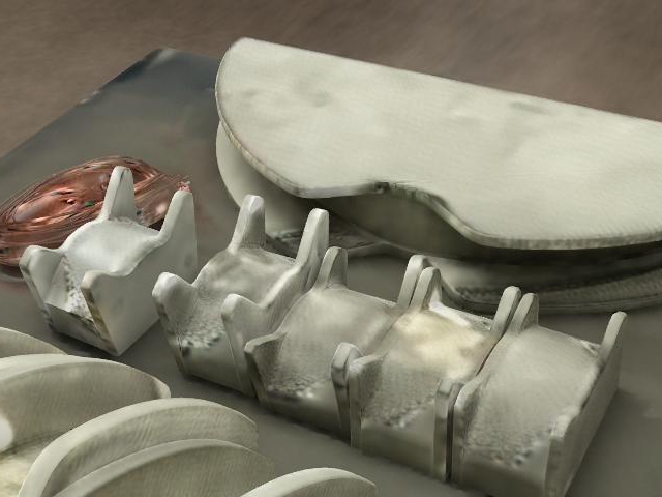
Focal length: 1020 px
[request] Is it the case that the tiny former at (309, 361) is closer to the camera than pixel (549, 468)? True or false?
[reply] false
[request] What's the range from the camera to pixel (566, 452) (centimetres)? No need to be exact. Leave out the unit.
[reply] 26
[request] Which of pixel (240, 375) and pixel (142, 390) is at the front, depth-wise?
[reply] pixel (142, 390)
